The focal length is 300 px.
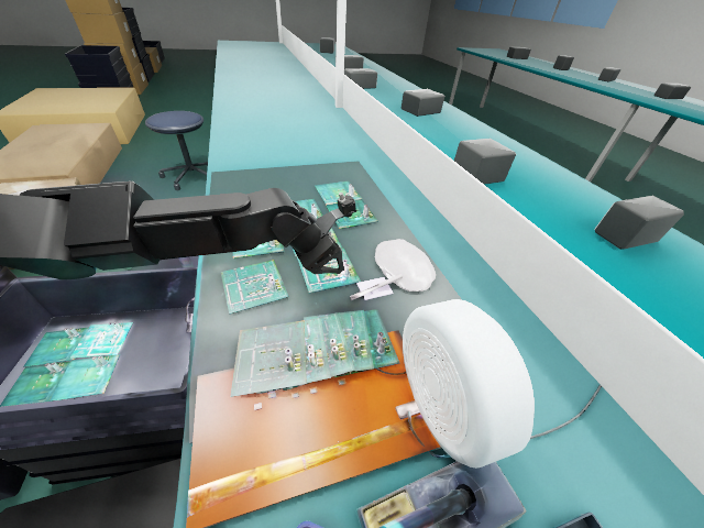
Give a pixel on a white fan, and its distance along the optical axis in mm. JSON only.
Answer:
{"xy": [448, 391], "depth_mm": 367}

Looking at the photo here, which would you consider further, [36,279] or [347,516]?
[36,279]

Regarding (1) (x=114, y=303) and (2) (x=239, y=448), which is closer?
(2) (x=239, y=448)

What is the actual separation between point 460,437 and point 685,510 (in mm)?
362

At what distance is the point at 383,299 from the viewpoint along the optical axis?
66.3 centimetres

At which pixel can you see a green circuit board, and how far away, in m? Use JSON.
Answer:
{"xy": [88, 370], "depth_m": 0.872}

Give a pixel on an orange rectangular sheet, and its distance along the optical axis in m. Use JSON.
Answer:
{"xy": [281, 439], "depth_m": 0.442}

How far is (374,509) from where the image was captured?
374 mm

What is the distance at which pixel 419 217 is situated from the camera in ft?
3.022

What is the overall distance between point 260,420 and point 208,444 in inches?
2.91

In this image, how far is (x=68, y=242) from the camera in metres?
0.384

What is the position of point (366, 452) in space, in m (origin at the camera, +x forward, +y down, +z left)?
(0.436, 0.273, -0.021)

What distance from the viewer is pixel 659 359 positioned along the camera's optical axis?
0.452 meters

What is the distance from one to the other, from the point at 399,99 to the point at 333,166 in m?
1.101

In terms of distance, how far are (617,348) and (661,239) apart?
67.0 cm

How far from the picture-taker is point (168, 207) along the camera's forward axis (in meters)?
0.414

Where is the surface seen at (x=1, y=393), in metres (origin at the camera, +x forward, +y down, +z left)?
(0.817, 0.351, 0.950)

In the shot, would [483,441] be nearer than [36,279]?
Yes

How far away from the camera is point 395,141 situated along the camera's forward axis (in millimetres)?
1159

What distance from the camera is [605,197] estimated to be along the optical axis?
42.96 inches
